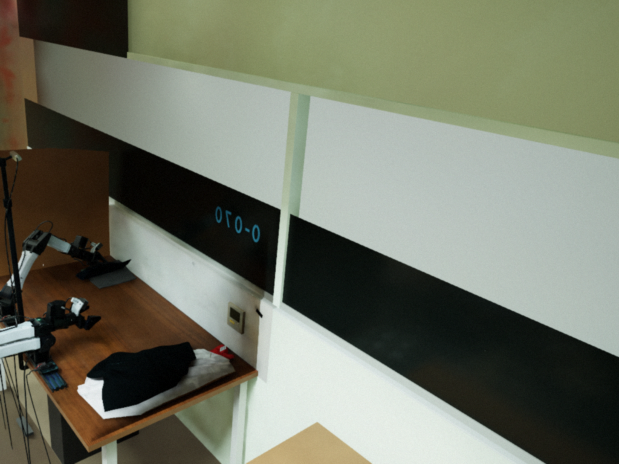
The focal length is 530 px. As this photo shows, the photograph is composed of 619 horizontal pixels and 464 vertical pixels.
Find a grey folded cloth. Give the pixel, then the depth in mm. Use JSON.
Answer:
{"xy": [103, 280], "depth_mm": 3212}

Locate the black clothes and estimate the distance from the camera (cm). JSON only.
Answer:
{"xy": [141, 385], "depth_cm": 224.0}

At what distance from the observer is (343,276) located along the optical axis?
2.045 m

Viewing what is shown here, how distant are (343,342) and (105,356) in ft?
3.847

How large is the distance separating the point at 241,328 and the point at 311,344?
467 mm

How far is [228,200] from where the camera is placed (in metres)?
2.527

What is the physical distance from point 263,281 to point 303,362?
1.357ft

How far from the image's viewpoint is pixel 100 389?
2.236 m

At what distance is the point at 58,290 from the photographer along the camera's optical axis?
10.019ft

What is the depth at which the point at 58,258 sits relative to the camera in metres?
3.355

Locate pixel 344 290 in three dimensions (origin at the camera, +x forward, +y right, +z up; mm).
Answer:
(2055, 134, -225)

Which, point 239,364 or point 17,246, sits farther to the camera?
point 17,246

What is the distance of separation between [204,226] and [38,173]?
45.08 inches

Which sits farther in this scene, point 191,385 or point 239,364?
point 239,364

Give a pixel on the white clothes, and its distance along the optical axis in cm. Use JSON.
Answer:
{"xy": [201, 367], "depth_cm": 242.6}

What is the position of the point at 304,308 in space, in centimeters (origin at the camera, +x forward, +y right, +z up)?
(224.8, -2.2, -32.3)

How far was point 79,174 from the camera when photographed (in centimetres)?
326.6

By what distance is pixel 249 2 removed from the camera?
87.02 inches

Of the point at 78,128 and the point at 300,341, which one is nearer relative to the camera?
the point at 300,341

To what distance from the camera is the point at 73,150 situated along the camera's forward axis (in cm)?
318.4
